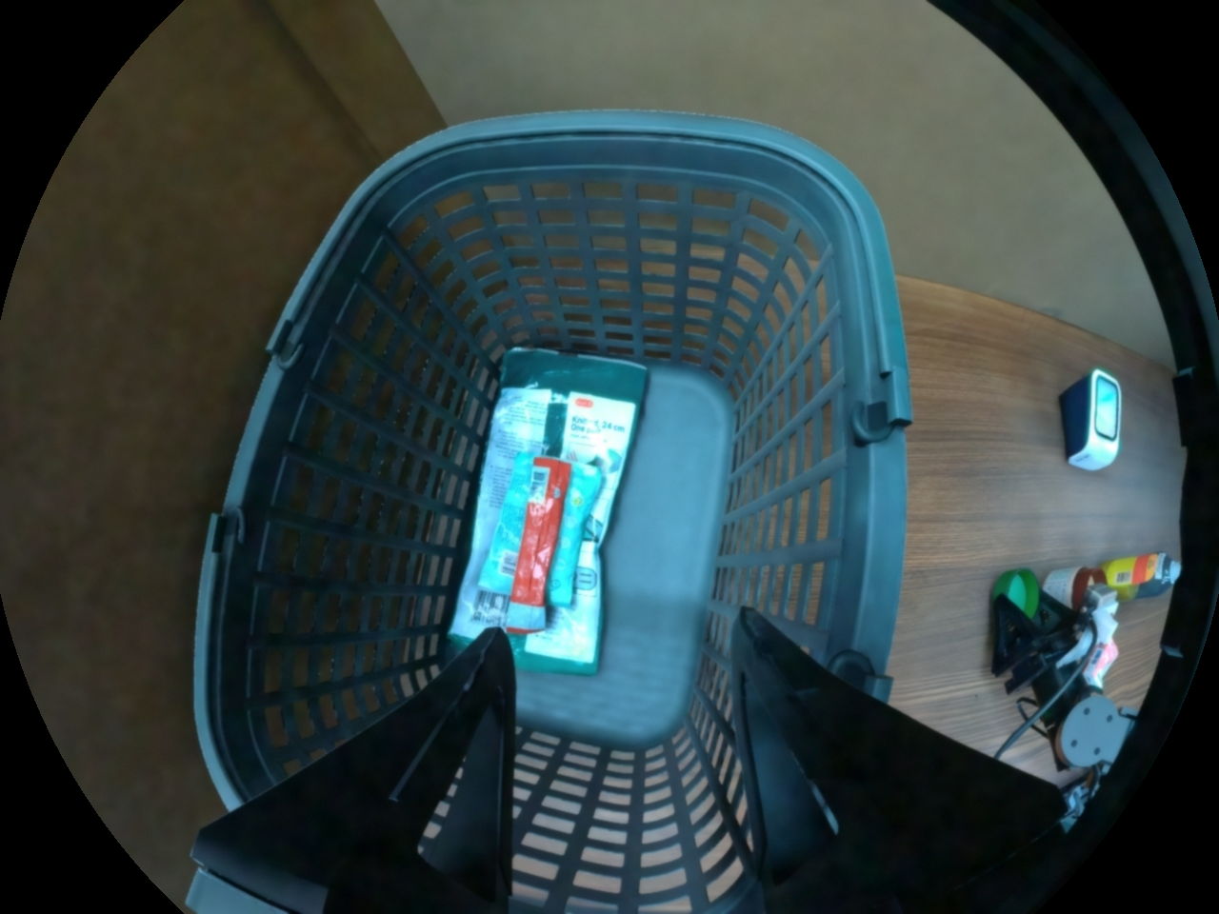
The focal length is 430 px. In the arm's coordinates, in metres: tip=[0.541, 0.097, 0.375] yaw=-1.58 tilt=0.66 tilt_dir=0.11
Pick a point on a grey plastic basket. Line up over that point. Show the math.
Grey plastic basket: at (655, 577)
Going straight down, the gripper lands at: (643, 593)
Gap right in the image ≈ 0.012 m
Gap up in the image ≈ 0.014 m
Image right, in the arm's axes = (cos(yaw), sin(yaw)) = (cos(-1.58), sin(-1.58)) = (-0.009, -1.000)
Image up, in the arm's axes = (-sin(yaw), cos(yaw)) = (1.000, -0.009)
Move = gap right × image right + gap up × image up = 0.012 × (-0.009, -1.000) + 0.014 × (1.000, -0.009) = (0.014, -0.012) m
New position = tip + move = (0.541, 0.097) + (0.014, -0.012) = (0.555, 0.085) m
Distance to move = √(0.014² + (-0.012)²) = 0.018 m
Already lined up (within 0.02 m)? 0.018 < 0.02, so yes
